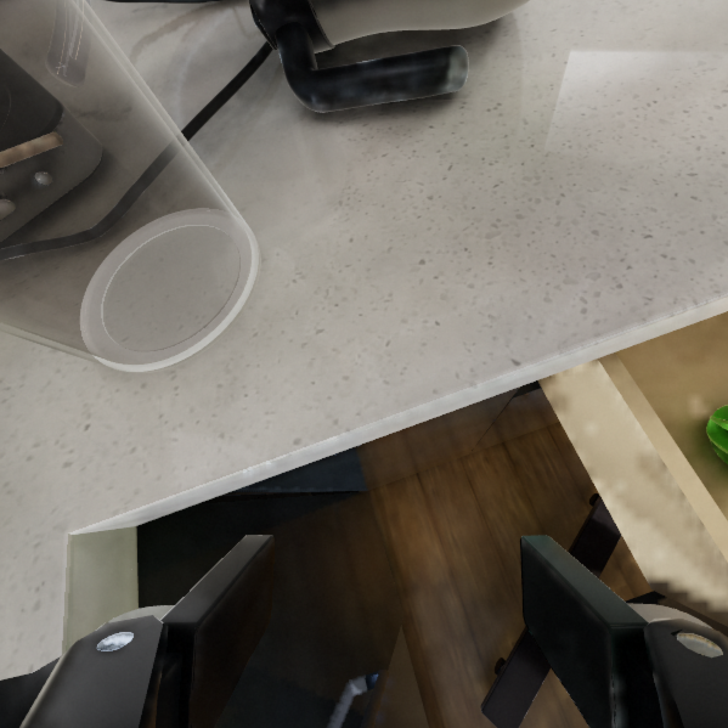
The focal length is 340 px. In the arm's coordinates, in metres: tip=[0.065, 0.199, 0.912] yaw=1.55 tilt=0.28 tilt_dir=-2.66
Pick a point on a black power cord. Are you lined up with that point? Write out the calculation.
Black power cord: pixel (210, 109)
Where the gripper would land: (435, 493)
Offset right in the image: about -0.131 m
Offset up in the image: about 0.260 m
Image right, in the arm's axes = (cos(yaw), sin(yaw)) = (cos(1.55), sin(1.55)) = (0.021, 1.000)
Image up, in the arm's axes = (-sin(yaw), cos(yaw)) = (-1.000, 0.021)
Move = offset right * image right + offset up * image up = -0.131 * (0.021, 1.000) + 0.260 * (-1.000, 0.021) = (-0.263, -0.126) m
New position = tip + move = (0.065, 0.199) + (-0.263, -0.126) = (-0.198, 0.073) m
Distance to move = sqrt((-0.263)^2 + (-0.126)^2) = 0.292 m
Lined up (within 0.02 m)? 0.292 >= 0.02, so no
